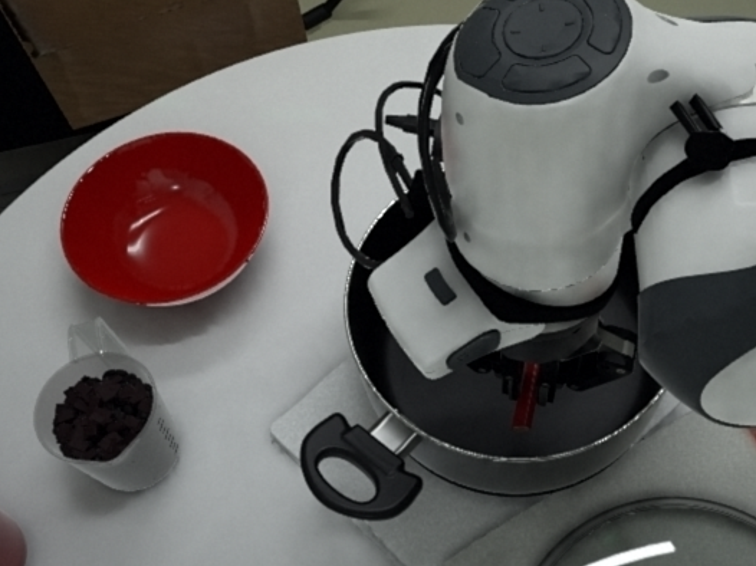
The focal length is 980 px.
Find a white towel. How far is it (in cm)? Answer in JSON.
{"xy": [421, 549], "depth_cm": 70.3}
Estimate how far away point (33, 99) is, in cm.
150.0
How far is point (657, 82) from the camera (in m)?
0.387
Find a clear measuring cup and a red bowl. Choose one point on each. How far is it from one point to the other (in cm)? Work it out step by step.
Clear measuring cup: pixel (84, 342), depth ≈ 68.3 cm
Red bowl: pixel (180, 243), depth ≈ 82.0 cm
Difference in the image plane ≈ 7.9 cm
Depth difference = 82.0 − 68.3 = 13.7 cm
Straight-line distance = √(difference in the image plane² + depth difference²) = √(7.9² + 13.7²) = 15.8 cm
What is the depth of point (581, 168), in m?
0.396
